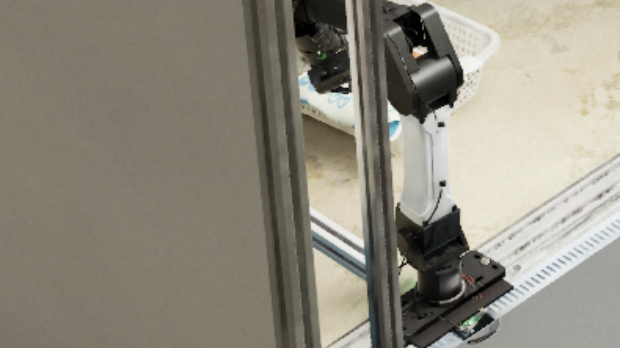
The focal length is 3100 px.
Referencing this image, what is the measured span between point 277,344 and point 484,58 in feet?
3.45

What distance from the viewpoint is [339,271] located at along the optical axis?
4428 millimetres

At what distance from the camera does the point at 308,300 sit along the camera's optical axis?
363.9 cm

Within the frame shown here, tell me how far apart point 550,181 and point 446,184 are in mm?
362

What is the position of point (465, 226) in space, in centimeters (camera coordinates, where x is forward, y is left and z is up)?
(448.9, -22.5, -7.6)

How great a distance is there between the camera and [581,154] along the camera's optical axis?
4.60 meters

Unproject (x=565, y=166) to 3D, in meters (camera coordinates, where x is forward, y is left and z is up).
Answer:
(4.583, -0.379, 0.010)

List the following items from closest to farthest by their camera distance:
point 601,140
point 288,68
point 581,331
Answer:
1. point 288,68
2. point 581,331
3. point 601,140

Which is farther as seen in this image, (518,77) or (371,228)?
(518,77)

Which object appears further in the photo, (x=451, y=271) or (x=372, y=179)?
(x=451, y=271)

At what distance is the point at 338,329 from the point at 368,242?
0.56 metres

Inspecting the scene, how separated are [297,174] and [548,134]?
118.7 cm

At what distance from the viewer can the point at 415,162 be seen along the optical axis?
4202 millimetres

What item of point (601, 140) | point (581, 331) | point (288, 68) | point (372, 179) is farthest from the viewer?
point (601, 140)

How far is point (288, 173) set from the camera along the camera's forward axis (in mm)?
3507

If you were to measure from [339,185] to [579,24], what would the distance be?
21.07 inches

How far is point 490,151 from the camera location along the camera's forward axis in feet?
15.17

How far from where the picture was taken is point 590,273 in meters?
4.39

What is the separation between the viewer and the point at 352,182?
458.6cm

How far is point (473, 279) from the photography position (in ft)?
14.34

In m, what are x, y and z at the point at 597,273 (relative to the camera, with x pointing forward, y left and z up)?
(4.389, -0.407, -0.141)

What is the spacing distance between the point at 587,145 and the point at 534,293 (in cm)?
34.8
